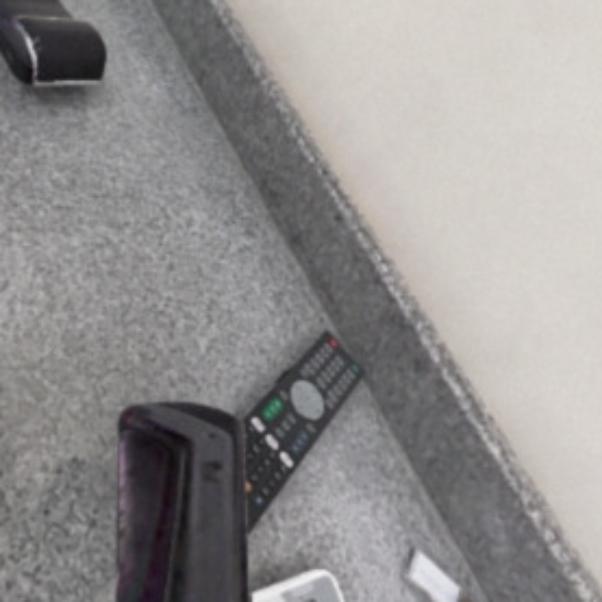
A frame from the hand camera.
**Question:** how far away is the black remote control located at (307, 383) from the camera in this shot
**Answer:** 37.7 cm.

**Question:** Camera distance of pixel (487, 138)?
**Answer:** 38.1 cm.

**Question:** what is distance of pixel (594, 157) to the camera
**Answer:** 35.1 cm.

**Question:** How far into the scene is pixel (287, 468), counting from the camera?
**Answer:** 32.4 cm.

**Question:** What's the distance from my viewpoint to pixel (35, 120)?
**Answer:** 34.5 cm.

**Question:** Under 90 cm from the camera, pixel (301, 298)?
**Answer:** Yes.

**Question:** How far from the camera would you say pixel (294, 516) is?
**Answer:** 33.6 cm.

